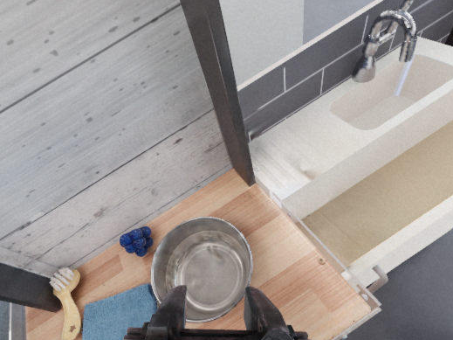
> what depth is the blue grapes at
Answer in a sentence.
From where the picture was taken, the blue grapes are about 33.8 cm away.
> Distance of the silver bowl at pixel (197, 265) from the gripper fingertips? Answer in a sentence.
The gap from the gripper tips to the silver bowl is around 15.5 cm.
> How far is the yellow brush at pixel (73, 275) from where the fingertips are? Answer in a sentence.
The distance separating the yellow brush from the fingertips is 27.3 cm.
> How far forward of the tool tip is point (70, 319), along the tool axis? Answer in a sentence.
The gripper's remaining advance to be level with point (70, 319) is 15.3 cm.
> What's the remaining forward stroke to point (52, 281)? Answer in a sentence.
Projected onto the approach axis, the distance from the fingertips to point (52, 281) comes to 17.0 cm.
> How much should the claw move across and up or down to aim at point (70, 319)? Answer in a sentence.
Depth aside, aligning with point (70, 319) needs a move of 19.0 cm left and 11.6 cm down.
> Relative to my fingertips, how far to the side is the blue grapes? Answer in a sentence.
The lateral shift required before the jaws line up with the blue grapes is 10.3 cm left.
> Is point (52, 281) to the gripper's left or to its right? Tell me briefly.
Point (52, 281) is positioned to the gripper's left.
